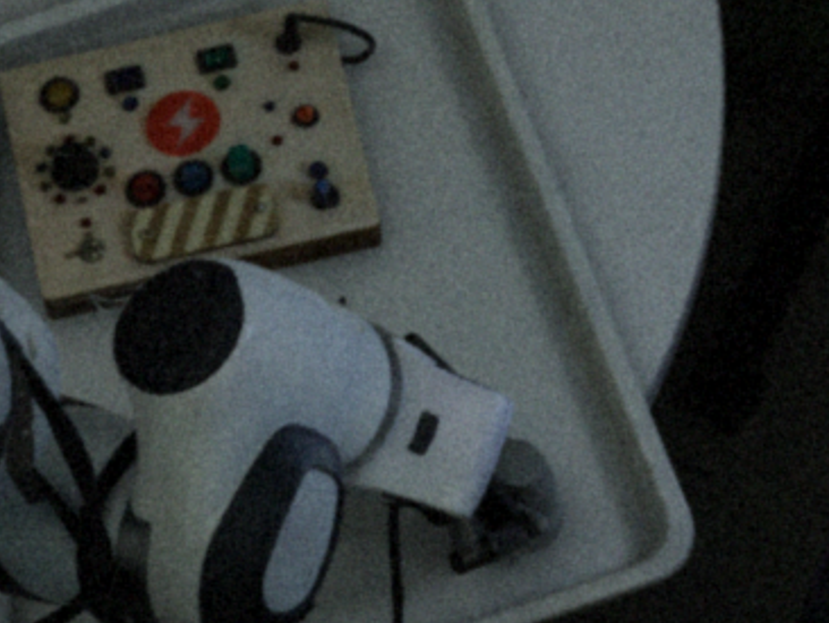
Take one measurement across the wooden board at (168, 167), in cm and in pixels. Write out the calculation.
True size ≈ 19.6 cm
Edge pixels: (21, 201), (357, 124)
Apparent size = sqrt((357 - 21)^2 + (201 - 124)^2) = 345 px
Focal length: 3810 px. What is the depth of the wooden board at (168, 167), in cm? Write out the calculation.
Depth = focal length * true size / apparent size = 3810 * 19.6 / 345 = 216.5 cm
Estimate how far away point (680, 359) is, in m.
2.914
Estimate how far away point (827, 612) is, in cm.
161.5
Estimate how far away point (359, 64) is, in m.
2.213
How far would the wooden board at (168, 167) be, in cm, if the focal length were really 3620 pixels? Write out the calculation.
Depth = focal length * true size / apparent size = 3620 * 19.6 / 345 = 205.7 cm
